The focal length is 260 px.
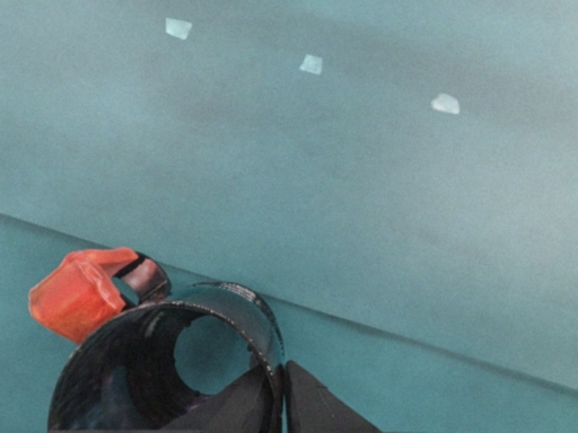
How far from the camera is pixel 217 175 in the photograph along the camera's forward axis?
170mm

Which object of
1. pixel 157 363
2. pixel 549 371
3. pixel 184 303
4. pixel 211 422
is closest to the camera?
pixel 211 422

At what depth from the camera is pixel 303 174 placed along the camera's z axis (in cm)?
17.1

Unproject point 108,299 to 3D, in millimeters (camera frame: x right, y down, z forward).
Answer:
(-58, 27, 85)

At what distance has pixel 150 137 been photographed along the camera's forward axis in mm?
172

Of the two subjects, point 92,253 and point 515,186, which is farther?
point 515,186

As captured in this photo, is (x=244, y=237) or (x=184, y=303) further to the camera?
(x=244, y=237)

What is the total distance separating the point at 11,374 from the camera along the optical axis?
0.161 metres

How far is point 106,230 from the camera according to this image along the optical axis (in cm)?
16.7

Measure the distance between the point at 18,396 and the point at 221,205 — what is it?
0.168 m

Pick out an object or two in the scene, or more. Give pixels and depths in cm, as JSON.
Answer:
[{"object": "black container", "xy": [104, 325], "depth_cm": 8.5}, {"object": "small white scrap", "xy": [312, 65], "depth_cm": 17.6}]

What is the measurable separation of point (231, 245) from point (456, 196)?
14.8 cm

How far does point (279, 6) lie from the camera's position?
0.587 ft

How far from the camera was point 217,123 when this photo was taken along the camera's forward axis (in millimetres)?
173

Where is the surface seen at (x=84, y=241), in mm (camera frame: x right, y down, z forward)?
(-129, 16, 167)

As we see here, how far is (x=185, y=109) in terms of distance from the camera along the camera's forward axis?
0.173 metres

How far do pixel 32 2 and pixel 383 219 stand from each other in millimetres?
274

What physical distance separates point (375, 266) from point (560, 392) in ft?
0.449
